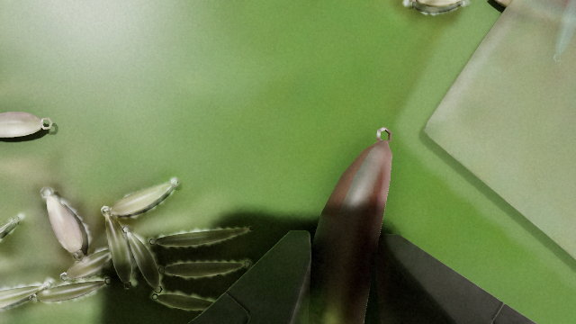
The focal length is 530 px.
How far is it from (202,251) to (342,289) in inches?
1.34

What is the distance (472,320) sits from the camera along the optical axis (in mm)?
70

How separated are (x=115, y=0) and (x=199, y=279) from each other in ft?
0.21

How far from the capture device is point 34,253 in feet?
0.37

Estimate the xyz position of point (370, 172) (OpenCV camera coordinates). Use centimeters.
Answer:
(1.7, 0.2, 11.1)

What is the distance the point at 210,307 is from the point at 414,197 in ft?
0.24

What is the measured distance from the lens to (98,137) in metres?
0.12

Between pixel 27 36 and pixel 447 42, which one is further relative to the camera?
pixel 447 42

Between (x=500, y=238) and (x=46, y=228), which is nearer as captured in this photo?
(x=46, y=228)

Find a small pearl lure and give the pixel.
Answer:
[22, 120]

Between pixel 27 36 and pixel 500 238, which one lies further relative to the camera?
pixel 500 238

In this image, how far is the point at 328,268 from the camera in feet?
0.35

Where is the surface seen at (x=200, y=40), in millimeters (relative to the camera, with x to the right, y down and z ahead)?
(-20, -27, 119)

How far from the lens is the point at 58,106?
11.3cm

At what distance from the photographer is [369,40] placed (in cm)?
12.8

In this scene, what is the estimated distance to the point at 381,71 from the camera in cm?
12.9

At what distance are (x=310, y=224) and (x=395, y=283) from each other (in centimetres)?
3.6

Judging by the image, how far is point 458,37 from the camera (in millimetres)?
133
